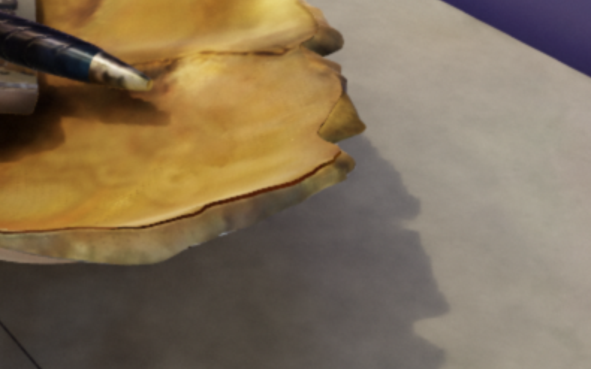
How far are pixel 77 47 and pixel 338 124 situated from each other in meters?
0.070

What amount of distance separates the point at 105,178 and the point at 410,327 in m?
0.080

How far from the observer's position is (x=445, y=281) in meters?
0.303

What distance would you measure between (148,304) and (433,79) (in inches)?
5.96

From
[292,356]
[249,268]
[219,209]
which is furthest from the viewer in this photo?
[249,268]

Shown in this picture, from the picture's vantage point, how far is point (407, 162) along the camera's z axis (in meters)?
0.352

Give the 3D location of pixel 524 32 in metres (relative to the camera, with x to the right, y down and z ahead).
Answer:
(0.083, -0.055, 0.441)

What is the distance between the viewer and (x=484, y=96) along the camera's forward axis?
1.285 ft

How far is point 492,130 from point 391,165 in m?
0.041

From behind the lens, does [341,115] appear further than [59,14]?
No

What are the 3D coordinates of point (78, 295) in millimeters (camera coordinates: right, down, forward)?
(-51, 26, 287)

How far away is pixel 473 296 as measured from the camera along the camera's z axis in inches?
11.77

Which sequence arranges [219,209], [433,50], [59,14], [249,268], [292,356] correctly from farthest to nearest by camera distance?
[433,50]
[59,14]
[249,268]
[292,356]
[219,209]

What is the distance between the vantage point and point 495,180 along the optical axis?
347 mm

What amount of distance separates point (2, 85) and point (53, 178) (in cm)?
2.6

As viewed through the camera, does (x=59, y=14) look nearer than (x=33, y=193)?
No

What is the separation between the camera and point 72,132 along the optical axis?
301mm

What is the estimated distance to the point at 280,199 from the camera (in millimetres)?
241

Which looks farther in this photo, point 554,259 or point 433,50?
point 433,50

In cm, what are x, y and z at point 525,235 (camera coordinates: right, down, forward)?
(6.1, 1.4, 32.4)

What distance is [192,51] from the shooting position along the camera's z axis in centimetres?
30.9

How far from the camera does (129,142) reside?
29.4 centimetres

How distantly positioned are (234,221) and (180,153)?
0.058 m
